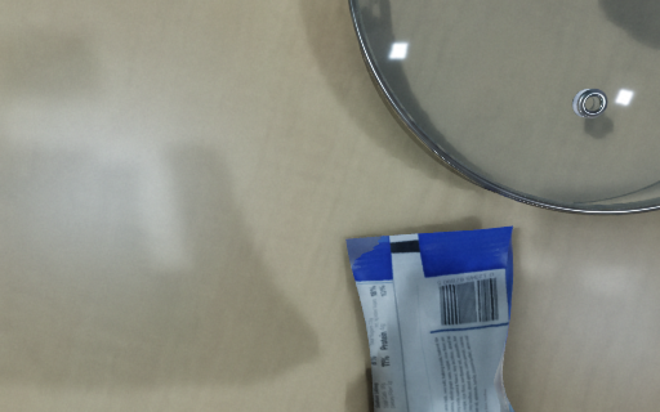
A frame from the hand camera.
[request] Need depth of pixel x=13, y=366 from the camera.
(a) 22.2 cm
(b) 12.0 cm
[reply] a
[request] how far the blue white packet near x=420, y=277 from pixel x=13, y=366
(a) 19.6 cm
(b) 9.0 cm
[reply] a
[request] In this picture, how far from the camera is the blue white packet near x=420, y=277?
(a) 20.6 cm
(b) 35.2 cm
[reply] a
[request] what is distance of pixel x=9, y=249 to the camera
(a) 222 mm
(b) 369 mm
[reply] a
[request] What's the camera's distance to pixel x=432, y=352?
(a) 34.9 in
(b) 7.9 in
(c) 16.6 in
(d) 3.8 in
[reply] b
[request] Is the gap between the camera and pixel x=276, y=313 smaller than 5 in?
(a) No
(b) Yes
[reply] a
